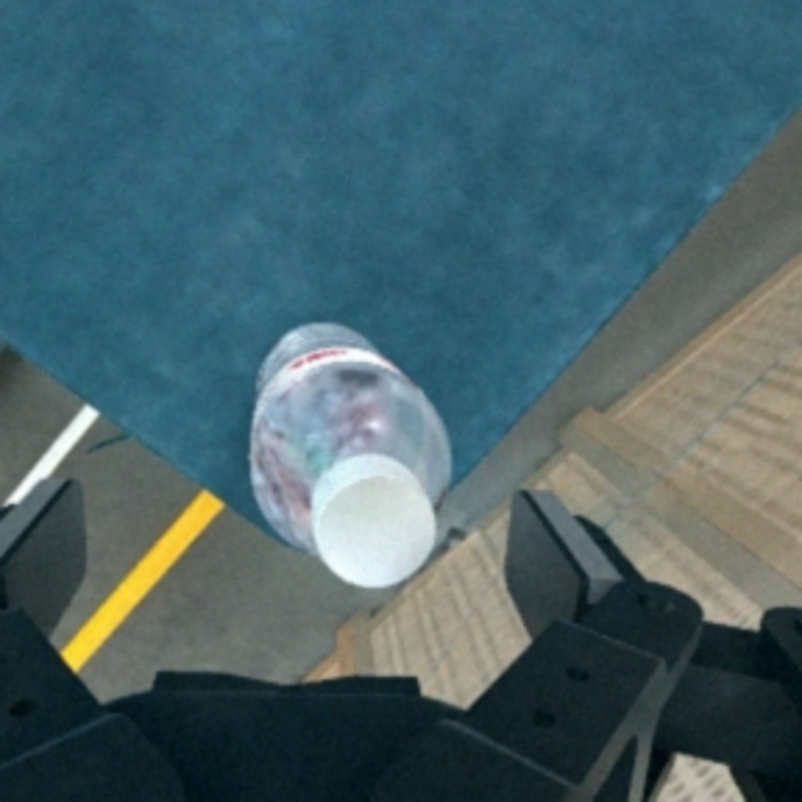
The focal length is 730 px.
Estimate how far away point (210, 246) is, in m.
0.376
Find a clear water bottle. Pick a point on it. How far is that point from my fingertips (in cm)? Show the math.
Where the fingertips would meet: at (297, 516), depth ≈ 15.2 cm
Clear water bottle: at (329, 405), depth ≈ 22.7 cm
Forward = object depth - fingertip depth = 22.7 - 15.2 = 7.5 cm
Right of the fingertips ≈ 0.8 cm
Down from the fingertips ≈ -2.3 cm
Straight-line distance = sqrt(forward^2 + right^2 + down^2) = sqrt(7.5^2 + 0.8^2 + (-2.3)^2) = 7.9 cm
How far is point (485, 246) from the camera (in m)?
0.376
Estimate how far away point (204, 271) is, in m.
0.379
